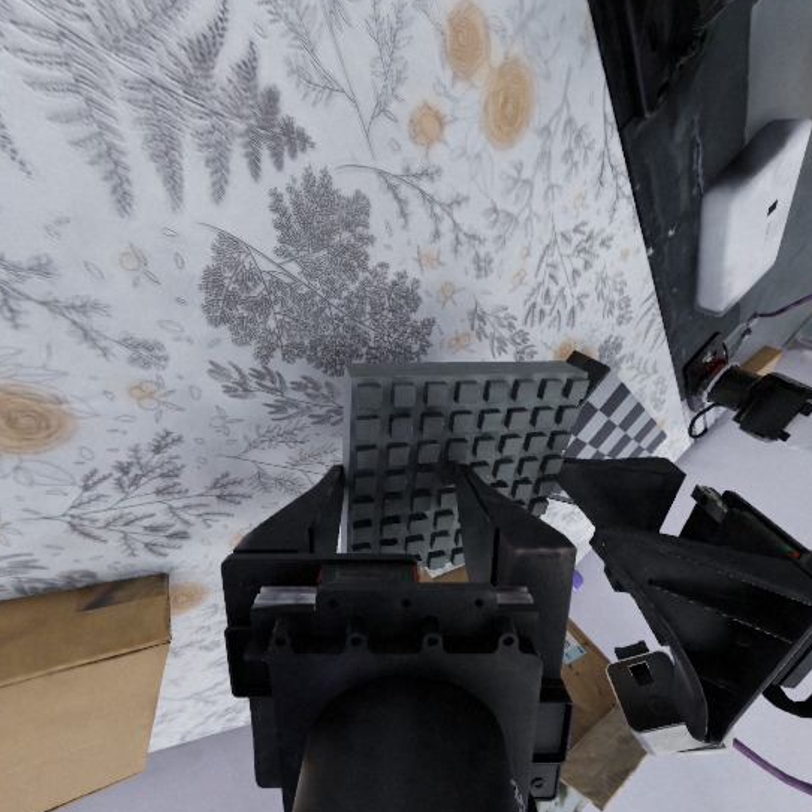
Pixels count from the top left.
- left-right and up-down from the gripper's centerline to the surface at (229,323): left 0.092 metres, then up 0.087 metres
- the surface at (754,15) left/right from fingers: right 0.259 metres
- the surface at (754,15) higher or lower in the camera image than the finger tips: higher
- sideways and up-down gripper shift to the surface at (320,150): left 0.039 metres, then up 0.168 metres
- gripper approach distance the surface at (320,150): 0.018 metres
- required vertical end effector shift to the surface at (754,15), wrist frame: up 0.307 metres
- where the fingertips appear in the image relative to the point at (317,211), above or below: below
